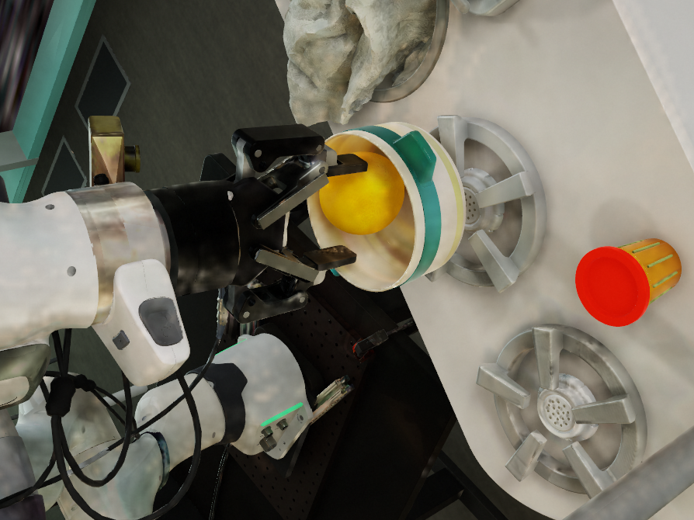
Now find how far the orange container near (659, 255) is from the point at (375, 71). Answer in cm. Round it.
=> 27
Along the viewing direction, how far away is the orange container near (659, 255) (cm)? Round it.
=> 59
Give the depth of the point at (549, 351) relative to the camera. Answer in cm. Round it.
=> 67
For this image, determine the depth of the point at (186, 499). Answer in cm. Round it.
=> 192
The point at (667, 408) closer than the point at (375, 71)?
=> yes
